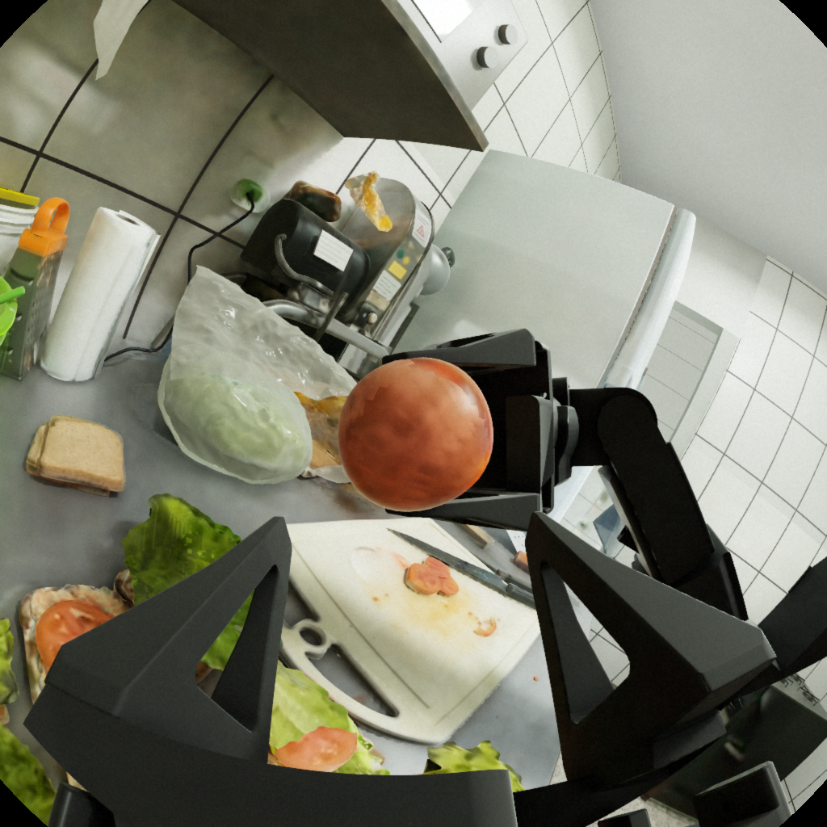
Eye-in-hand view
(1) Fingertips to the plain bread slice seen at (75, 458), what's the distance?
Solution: Approximately 33.4 centimetres.
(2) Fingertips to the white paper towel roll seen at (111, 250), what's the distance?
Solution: Approximately 43.9 centimetres.
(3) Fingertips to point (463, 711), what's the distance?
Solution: Approximately 27.5 centimetres.
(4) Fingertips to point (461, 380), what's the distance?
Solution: Approximately 6.3 centimetres.
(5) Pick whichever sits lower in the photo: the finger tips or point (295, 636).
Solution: Point (295, 636).
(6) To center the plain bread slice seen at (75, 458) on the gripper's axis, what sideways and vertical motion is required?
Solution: 30.1 centimetres left, then 6.8 centimetres down.
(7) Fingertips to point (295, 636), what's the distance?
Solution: Approximately 22.6 centimetres.
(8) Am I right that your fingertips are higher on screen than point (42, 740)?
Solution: Yes.
